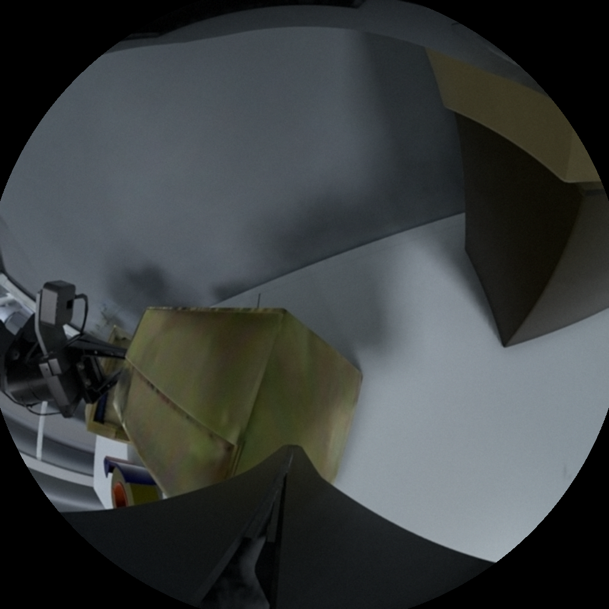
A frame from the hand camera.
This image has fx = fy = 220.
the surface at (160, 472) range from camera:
72 millimetres
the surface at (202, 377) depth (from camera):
87 millimetres
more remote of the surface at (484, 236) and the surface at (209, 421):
the surface at (484, 236)
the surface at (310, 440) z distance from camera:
100 millimetres
